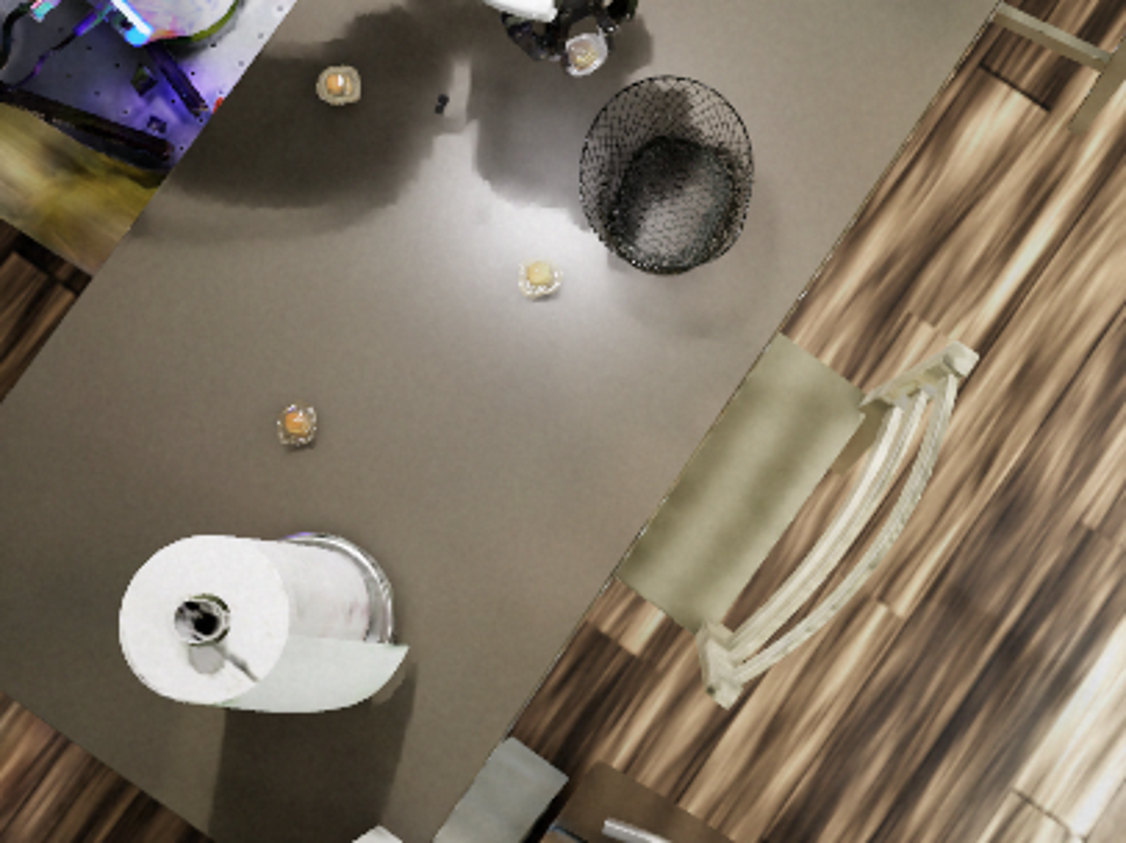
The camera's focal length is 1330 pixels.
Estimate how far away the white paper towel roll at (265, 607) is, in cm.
113.4
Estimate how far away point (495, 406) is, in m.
1.408
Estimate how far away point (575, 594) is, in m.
1.388
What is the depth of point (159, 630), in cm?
108.2
